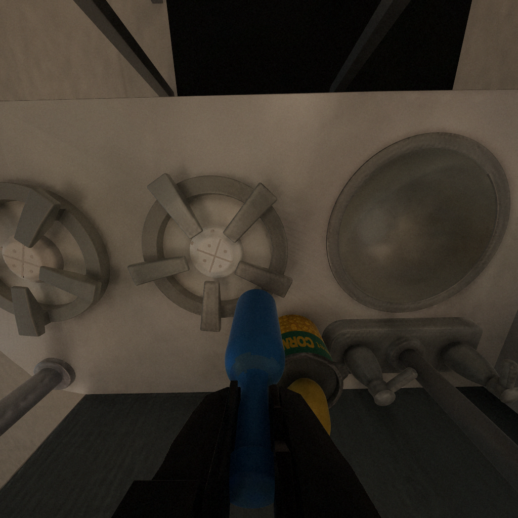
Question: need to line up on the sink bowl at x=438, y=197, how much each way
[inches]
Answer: right: 7.6, up: 5.3

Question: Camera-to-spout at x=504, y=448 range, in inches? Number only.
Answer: 4.2

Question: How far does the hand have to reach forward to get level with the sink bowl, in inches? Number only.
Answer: 4.4

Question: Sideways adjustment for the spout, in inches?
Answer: right: 5.7

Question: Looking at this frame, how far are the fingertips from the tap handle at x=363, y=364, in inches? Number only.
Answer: 5.4

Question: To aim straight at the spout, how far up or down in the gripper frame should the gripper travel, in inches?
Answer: down: 1.9

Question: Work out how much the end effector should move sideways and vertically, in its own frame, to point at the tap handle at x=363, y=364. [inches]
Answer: right: 3.8, down: 1.1

